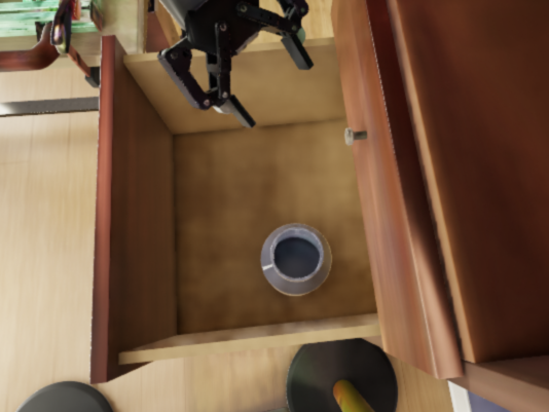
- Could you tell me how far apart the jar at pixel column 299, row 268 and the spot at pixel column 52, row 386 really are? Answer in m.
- 1.093 metres
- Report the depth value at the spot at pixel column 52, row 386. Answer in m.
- 1.228 metres
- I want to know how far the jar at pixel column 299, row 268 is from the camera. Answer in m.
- 0.559 metres
